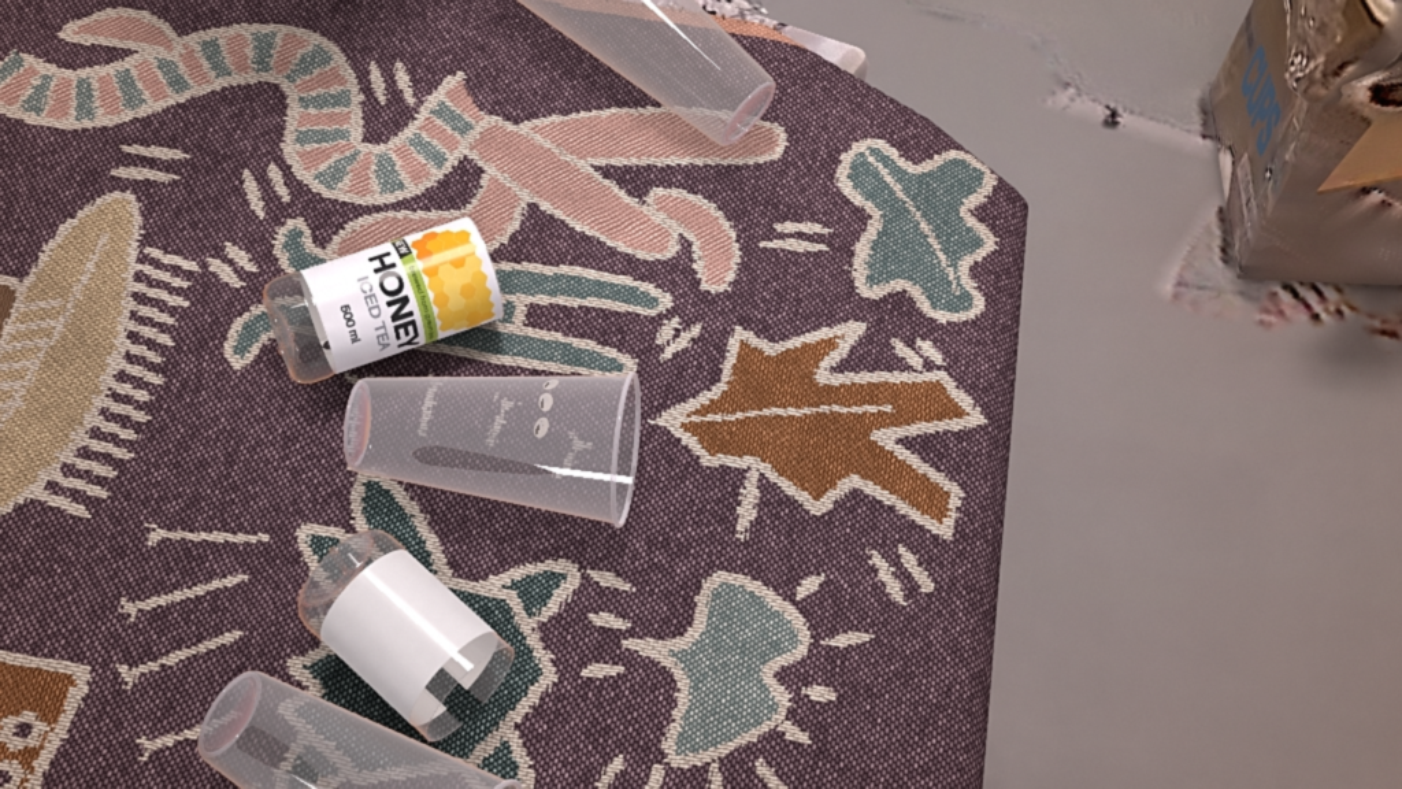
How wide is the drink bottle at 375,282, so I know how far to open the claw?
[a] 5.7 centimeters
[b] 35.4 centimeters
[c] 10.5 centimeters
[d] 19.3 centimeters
a
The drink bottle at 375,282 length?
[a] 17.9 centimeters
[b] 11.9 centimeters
b
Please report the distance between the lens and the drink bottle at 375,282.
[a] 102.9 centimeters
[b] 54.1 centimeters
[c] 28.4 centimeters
a
